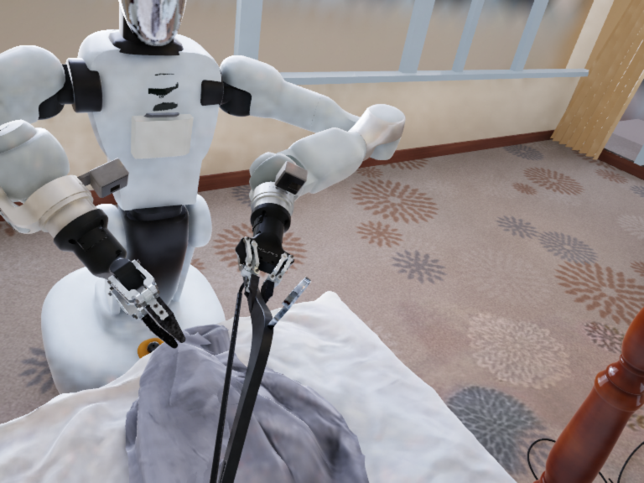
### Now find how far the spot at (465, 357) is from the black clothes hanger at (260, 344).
About 1647mm.

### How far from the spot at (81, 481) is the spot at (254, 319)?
About 440mm.

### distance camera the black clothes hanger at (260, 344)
About 612mm.

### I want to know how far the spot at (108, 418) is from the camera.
About 912mm.

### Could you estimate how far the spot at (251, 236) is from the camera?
About 2575mm.

